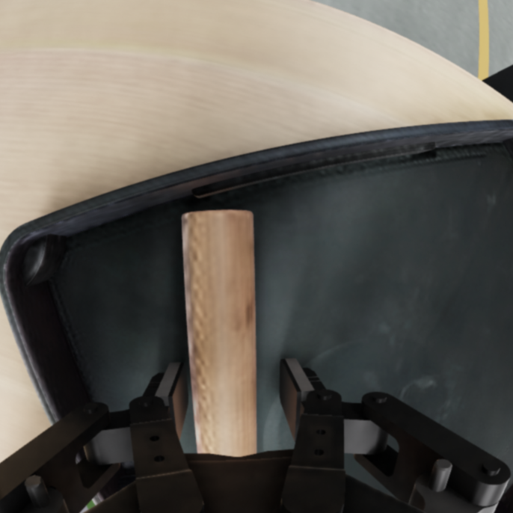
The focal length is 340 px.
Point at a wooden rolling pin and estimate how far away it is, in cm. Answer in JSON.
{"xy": [217, 247], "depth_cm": 11.8}
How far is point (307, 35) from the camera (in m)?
0.132
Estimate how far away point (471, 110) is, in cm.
13.8
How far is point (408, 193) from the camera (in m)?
0.142
